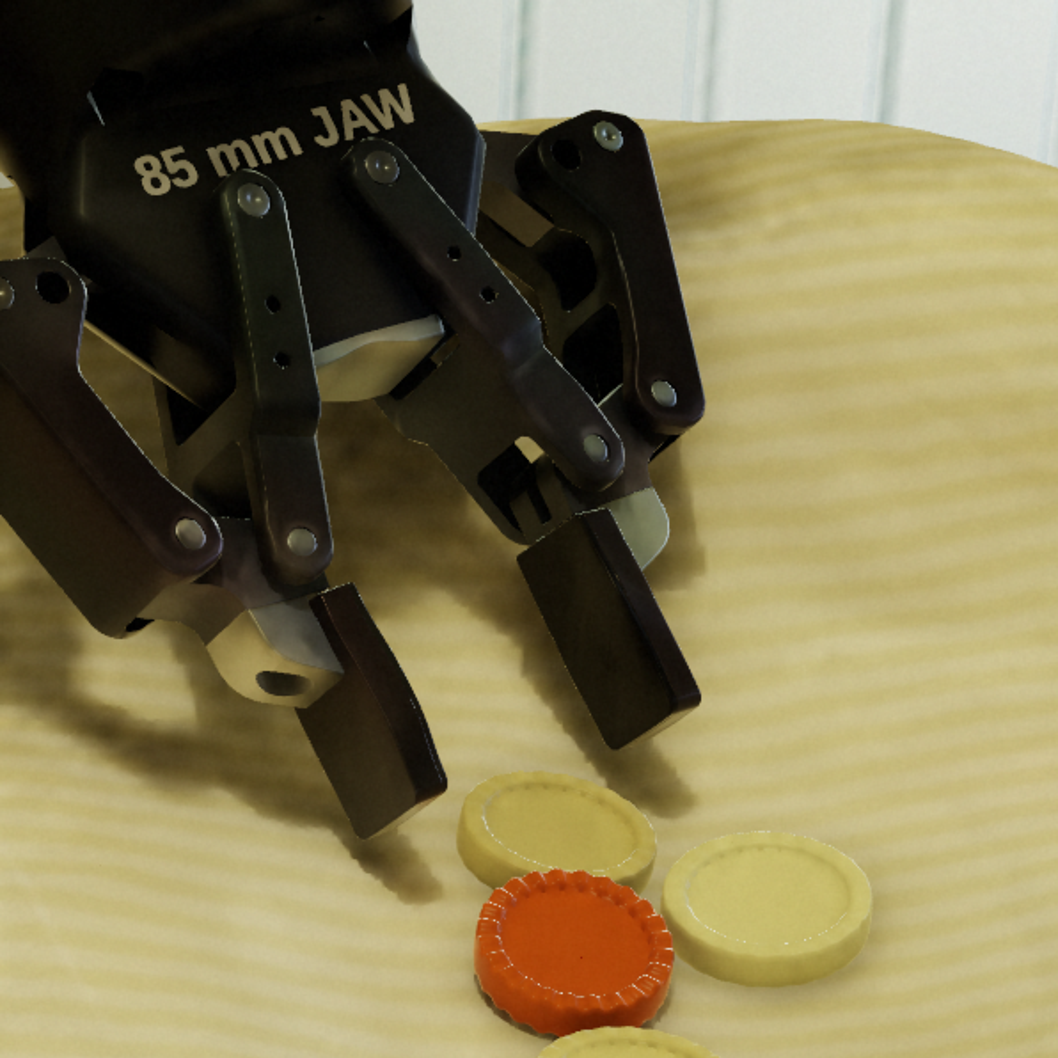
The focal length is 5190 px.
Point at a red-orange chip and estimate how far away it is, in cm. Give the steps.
Pixel: (544, 952)
Edge pixels: (474, 960), (672, 942)
Apparent size = √((672 - 474)² + (960 - 942)²) = 199 px
Real size ≈ 3.2 cm
Depth = focal length × real size / apparent size = 5190 × 3.2 / 199 = 83.5 cm
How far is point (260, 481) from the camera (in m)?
0.81
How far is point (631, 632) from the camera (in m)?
0.84
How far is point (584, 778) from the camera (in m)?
0.86
